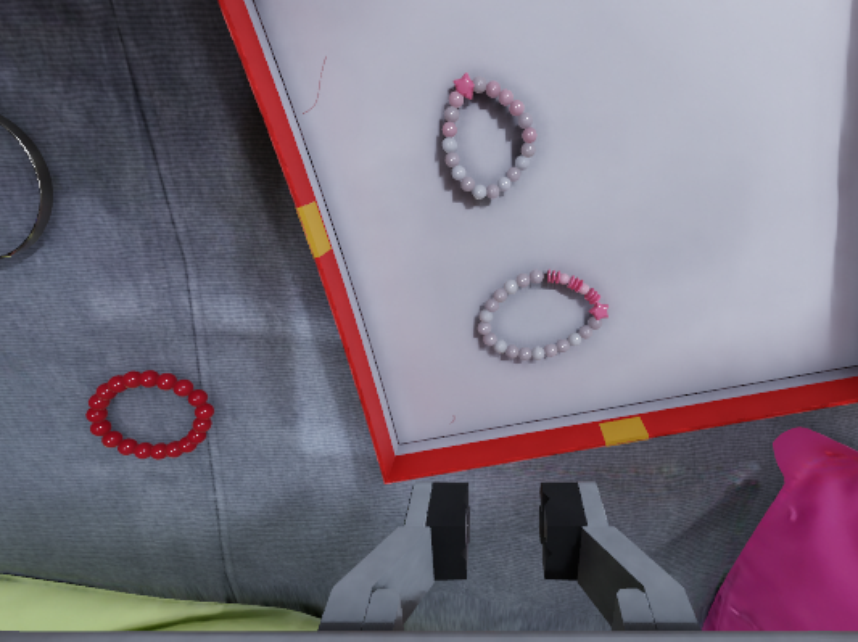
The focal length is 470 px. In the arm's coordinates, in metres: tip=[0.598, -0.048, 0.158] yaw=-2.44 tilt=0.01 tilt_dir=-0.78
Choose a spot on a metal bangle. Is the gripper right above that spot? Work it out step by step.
Metal bangle: pixel (37, 160)
Going straight down, the gripper lands at: (500, 323)
Gap right in the picture ≈ -0.213 m
Gap up in the picture ≈ 0.082 m
Picture right, in the arm's axes = (cos(yaw), sin(yaw)) = (cos(-2.44), sin(-2.44)) = (-0.764, -0.645)
Picture up, in the arm's axes = (-sin(yaw), cos(yaw)) = (0.645, -0.764)
Move = gap right × picture right + gap up × picture up = -0.213 × (-0.764, -0.645) + 0.082 × (0.645, -0.764) = (0.216, 0.075) m
New position = tip + move = (0.598, -0.048) + (0.216, 0.075) = (0.814, 0.027) m
Distance to move = √(0.216² + 0.075²) = 0.229 m
Lined up (within 0.02 m)? 0.229 ≥ 0.02, so no
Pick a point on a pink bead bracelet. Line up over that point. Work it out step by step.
Pink bead bracelet: pixel (490, 87)
Going straight down, the gripper lands at: (500, 323)
Gap right in the picture ≈ -0.005 m
Gap up in the picture ≈ 0.112 m
Picture right, in the arm's axes = (cos(yaw), sin(yaw)) = (cos(-2.44), sin(-2.44)) = (-0.764, -0.645)
Picture up, in the arm's axes = (-sin(yaw), cos(yaw)) = (0.645, -0.764)
Move = gap right × picture right + gap up × picture up = -0.005 × (-0.764, -0.645) + 0.112 × (0.645, -0.764) = (0.076, -0.082) m
New position = tip + move = (0.598, -0.048) + (0.076, -0.082) = (0.674, -0.130) m
Distance to move = √(0.076² + (-0.082)²) = 0.112 m
Lined up before the move (within 0.02 m)? 0.112 ≥ 0.02, so no
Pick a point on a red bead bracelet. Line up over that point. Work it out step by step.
Red bead bracelet: pixel (144, 448)
Going straight down, the gripper lands at: (500, 323)
Gap right in the picture ≈ -0.206 m
Gap up in the picture ≈ -0.076 m
Picture right, in the arm's axes = (cos(yaw), sin(yaw)) = (cos(-2.44), sin(-2.44)) = (-0.764, -0.645)
Picture up, in the arm's axes = (-sin(yaw), cos(yaw)) = (0.645, -0.764)
Move = gap right × picture right + gap up × picture up = -0.206 × (-0.764, -0.645) + (-0.076) × (0.645, -0.764) = (0.108, 0.191) m
New position = tip + move = (0.598, -0.048) + (0.108, 0.191) = (0.706, 0.143) m
Distance to move = √(0.108² + 0.191²) = 0.219 m
Lined up before the move (within 0.02 m)? 0.219 ≥ 0.02, so no
